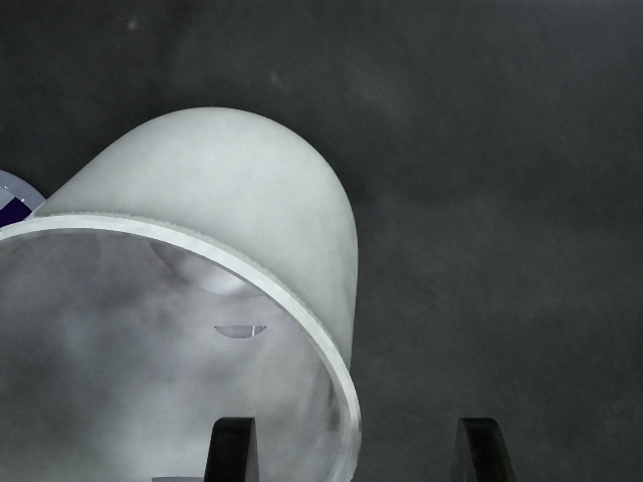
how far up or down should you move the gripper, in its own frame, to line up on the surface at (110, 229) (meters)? up by 0.042 meters
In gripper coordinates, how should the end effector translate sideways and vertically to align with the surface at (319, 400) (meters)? left by 0.007 meters / down by 0.019 meters
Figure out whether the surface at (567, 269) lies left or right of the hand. right
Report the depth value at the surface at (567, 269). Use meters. ~0.225 meters
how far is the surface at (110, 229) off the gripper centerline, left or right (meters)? left by 0.042 meters
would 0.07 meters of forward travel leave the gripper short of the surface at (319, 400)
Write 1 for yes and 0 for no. 0
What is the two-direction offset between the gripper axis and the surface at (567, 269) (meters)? right by 0.070 meters / down by 0.020 meters
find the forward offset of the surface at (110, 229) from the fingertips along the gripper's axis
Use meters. ~0.010 meters
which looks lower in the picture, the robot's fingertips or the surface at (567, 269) the robot's fingertips
